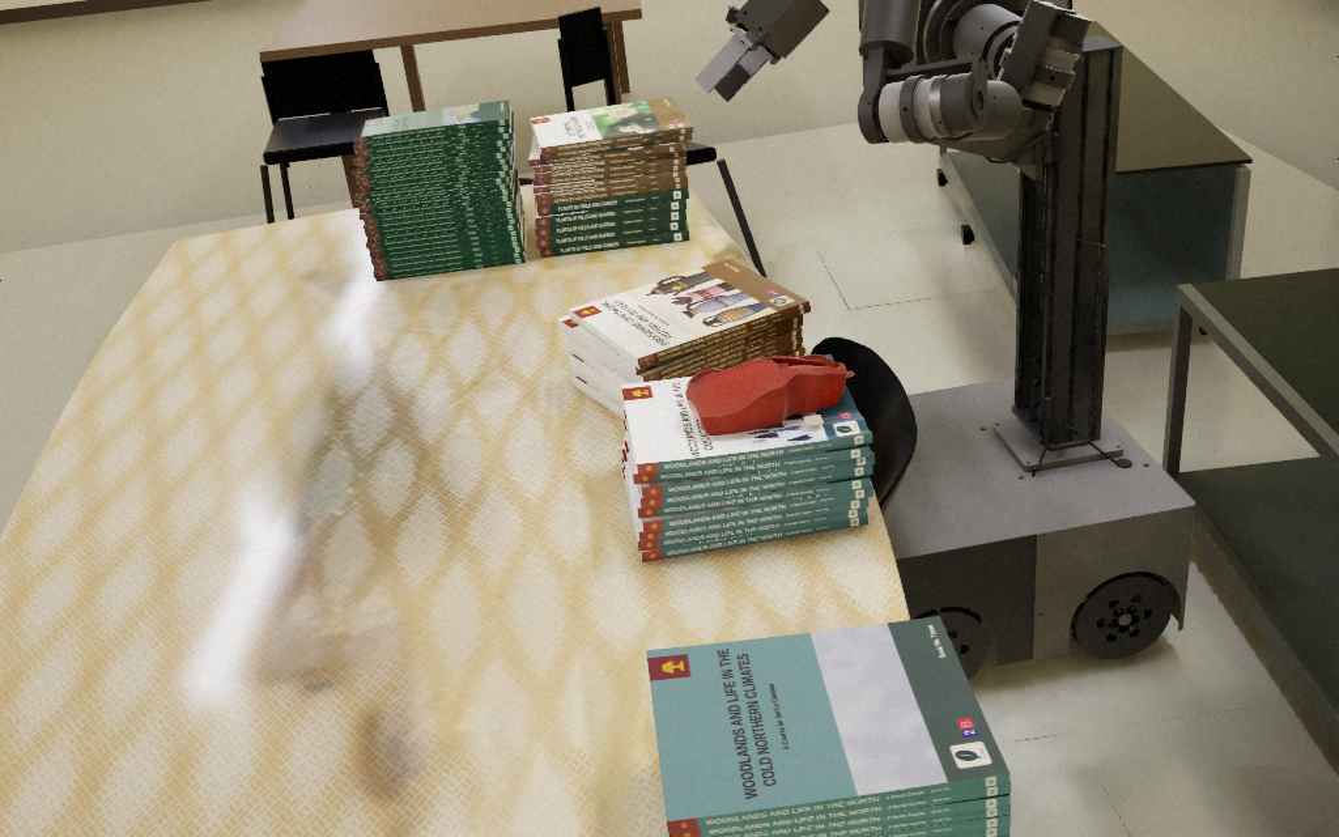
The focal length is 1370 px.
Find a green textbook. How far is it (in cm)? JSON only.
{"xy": [383, 128], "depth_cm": 249.0}
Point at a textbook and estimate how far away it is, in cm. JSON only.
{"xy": [594, 124], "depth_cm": 248.5}
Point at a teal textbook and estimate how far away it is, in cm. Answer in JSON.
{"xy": [840, 751], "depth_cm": 111.8}
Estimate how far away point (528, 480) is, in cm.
179.1
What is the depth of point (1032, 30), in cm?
172.7
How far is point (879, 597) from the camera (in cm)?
149.5
